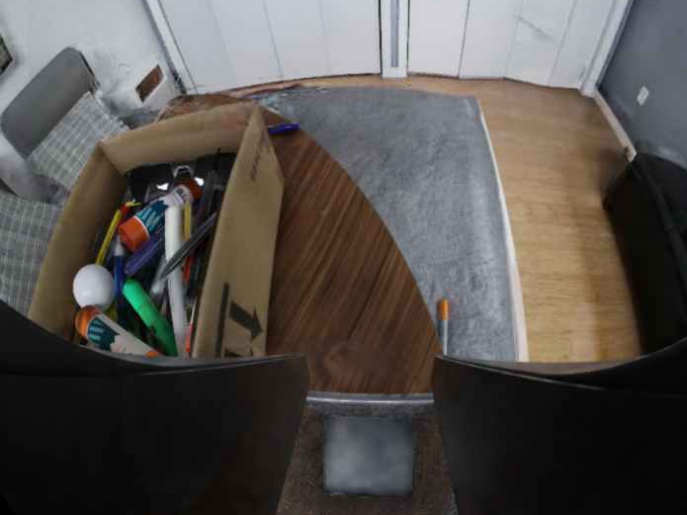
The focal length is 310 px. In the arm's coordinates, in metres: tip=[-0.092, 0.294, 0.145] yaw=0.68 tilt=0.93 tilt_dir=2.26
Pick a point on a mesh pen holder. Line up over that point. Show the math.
Mesh pen holder: pixel (382, 455)
Spot straight below the gripper: (379, 386)
Gap right in the image ≈ 0.002 m
Gap up in the image ≈ -0.055 m
Image right, in the arm's axes = (cos(yaw), sin(yaw)) = (cos(0.68), sin(0.68)) = (0.778, 0.629)
Image up, in the arm's axes = (-sin(yaw), cos(yaw)) = (-0.629, 0.778)
Move = gap right * image right + gap up * image up = 0.002 * (0.778, 0.629) + (-0.055) * (-0.629, 0.778) = (0.036, -0.042) m
Target = tip + move = (-0.092, 0.294) + (0.036, -0.042) = (-0.056, 0.252) m
Distance to move = sqrt(0.036^2 + (-0.042)^2) = 0.055 m
Lined up already (within 0.02 m)? 0.055 >= 0.02, so no
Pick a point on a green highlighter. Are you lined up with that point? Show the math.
Green highlighter: pixel (131, 290)
Spot straight below the gripper: (379, 386)
Gap right in the image ≈ -0.203 m
Gap up in the image ≈ 0.052 m
Image right, in the arm's axes = (cos(yaw), sin(yaw)) = (cos(0.68), sin(0.68)) = (0.778, 0.629)
Image up, in the arm's axes = (-sin(yaw), cos(yaw)) = (-0.629, 0.778)
Move = gap right * image right + gap up * image up = -0.203 * (0.778, 0.629) + 0.052 * (-0.629, 0.778) = (-0.191, -0.087) m
Target = tip + move = (-0.092, 0.294) + (-0.191, -0.087) = (-0.283, 0.207) m
Distance to move = sqrt((-0.191)^2 + (-0.087)^2) = 0.210 m
Lined up (within 0.02 m)? 0.210 >= 0.02, so no
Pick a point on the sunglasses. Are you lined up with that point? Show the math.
Sunglasses: pixel (163, 174)
Spot straight below the gripper: (379, 386)
Gap right in the image ≈ -0.200 m
Gap up in the image ≈ 0.162 m
Image right, in the arm's axes = (cos(yaw), sin(yaw)) = (cos(0.68), sin(0.68)) = (0.778, 0.629)
Image up, in the arm's axes = (-sin(yaw), cos(yaw)) = (-0.629, 0.778)
Move = gap right * image right + gap up * image up = -0.200 * (0.778, 0.629) + 0.162 * (-0.629, 0.778) = (-0.257, 0.000) m
Target = tip + move = (-0.092, 0.294) + (-0.257, 0.000) = (-0.349, 0.294) m
Distance to move = sqrt((-0.257)^2 + 0.000^2) = 0.257 m
Lined up (within 0.02 m)? 0.257 >= 0.02, so no
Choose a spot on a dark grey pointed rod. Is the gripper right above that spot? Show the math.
Dark grey pointed rod: pixel (169, 266)
Spot straight below the gripper: (379, 386)
Gap right in the image ≈ -0.141 m
Gap up in the image ≈ 0.063 m
Image right, in the arm's axes = (cos(yaw), sin(yaw)) = (cos(0.68), sin(0.68)) = (0.778, 0.629)
Image up, in the arm's axes = (-sin(yaw), cos(yaw)) = (-0.629, 0.778)
Move = gap right * image right + gap up * image up = -0.141 * (0.778, 0.629) + 0.063 * (-0.629, 0.778) = (-0.149, -0.040) m
Target = tip + move = (-0.092, 0.294) + (-0.149, -0.040) = (-0.241, 0.254) m
Distance to move = sqrt((-0.149)^2 + (-0.040)^2) = 0.154 m
Lined up (within 0.02 m)? 0.154 >= 0.02, so no
